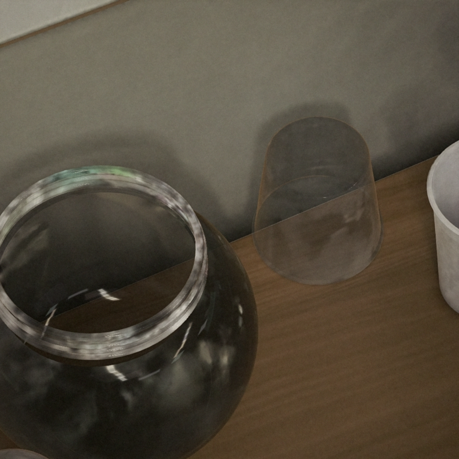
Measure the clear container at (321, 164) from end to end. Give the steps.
Physical size ≈ 11.3 cm
Edges: (307, 284), (339, 119)
Apparent size = √((339 − 307)² + (284 − 119)²) = 168 px
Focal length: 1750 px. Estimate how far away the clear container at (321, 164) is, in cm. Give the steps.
Distance = focal length × physical size ÷ apparent size = 1750 × 11.3 ÷ 168 = 117.7 cm
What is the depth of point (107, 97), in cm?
105.2
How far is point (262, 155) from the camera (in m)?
1.175
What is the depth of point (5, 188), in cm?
108.0
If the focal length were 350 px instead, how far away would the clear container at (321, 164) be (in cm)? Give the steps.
Distance = focal length × physical size ÷ apparent size = 350 × 11.3 ÷ 168 = 23.5 cm
